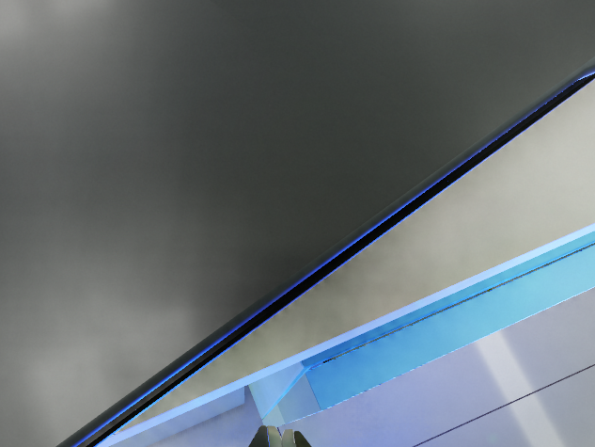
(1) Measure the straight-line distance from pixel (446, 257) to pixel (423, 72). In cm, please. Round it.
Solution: 8cm
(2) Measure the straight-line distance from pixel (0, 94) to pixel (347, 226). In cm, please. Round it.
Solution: 7cm
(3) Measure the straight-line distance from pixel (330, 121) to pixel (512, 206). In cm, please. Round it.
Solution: 10cm
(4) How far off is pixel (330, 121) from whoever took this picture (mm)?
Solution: 98mm
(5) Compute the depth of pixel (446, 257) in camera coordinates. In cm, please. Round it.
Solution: 17cm
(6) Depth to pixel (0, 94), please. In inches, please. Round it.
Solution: 4in
